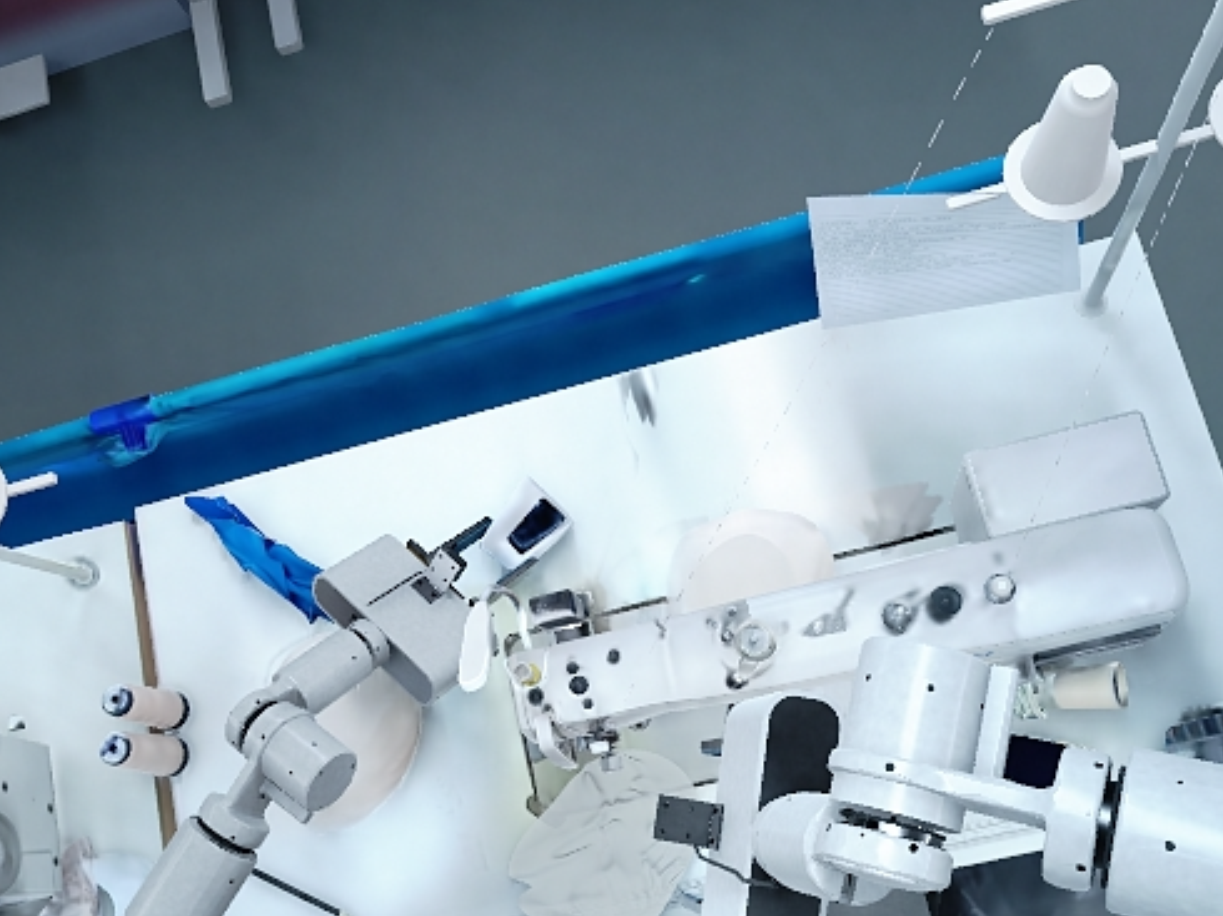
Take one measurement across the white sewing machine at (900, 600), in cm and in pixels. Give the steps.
Real size ~ 53.7 cm
Opposite edges: (514, 708), (1167, 526)
Size in pixels = sqrt((1167 - 514)**2 + (708 - 526)**2) = 678 px
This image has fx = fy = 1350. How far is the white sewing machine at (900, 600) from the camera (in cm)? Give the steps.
Distance = focal length * real size / size in pixels = 1350 * 53.7 / 678 = 106.9 cm
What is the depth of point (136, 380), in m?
2.423
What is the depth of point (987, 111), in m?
2.181
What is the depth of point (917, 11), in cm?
224.8
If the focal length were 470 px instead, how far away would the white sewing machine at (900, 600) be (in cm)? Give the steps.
Distance = focal length * real size / size in pixels = 470 * 53.7 / 678 = 37.2 cm
